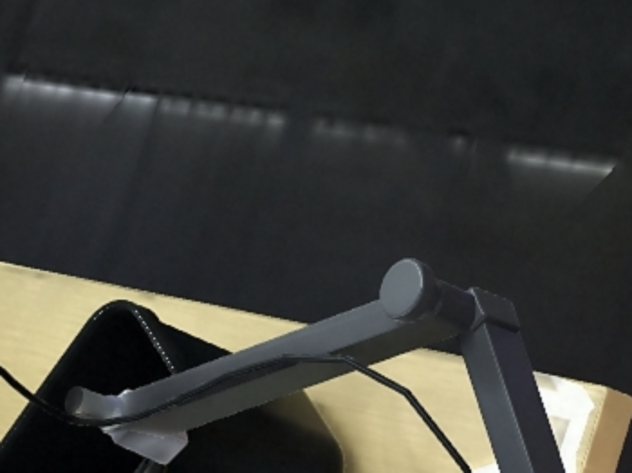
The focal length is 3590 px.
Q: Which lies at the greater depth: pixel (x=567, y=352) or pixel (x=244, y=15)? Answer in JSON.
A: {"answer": "pixel (x=244, y=15)"}
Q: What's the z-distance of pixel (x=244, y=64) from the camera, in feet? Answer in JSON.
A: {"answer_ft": 12.3}
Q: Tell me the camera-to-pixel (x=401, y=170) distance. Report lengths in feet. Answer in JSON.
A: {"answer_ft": 11.5}
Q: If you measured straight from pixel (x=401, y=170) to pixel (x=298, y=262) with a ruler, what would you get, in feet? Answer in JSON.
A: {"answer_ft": 0.5}
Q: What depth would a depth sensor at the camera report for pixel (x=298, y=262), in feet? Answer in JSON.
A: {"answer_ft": 11.7}
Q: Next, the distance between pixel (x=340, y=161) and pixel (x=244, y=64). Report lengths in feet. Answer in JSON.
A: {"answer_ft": 0.7}
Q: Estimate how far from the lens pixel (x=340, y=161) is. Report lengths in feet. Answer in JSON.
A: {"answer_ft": 11.7}
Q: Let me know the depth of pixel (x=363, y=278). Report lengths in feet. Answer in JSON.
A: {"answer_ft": 11.5}
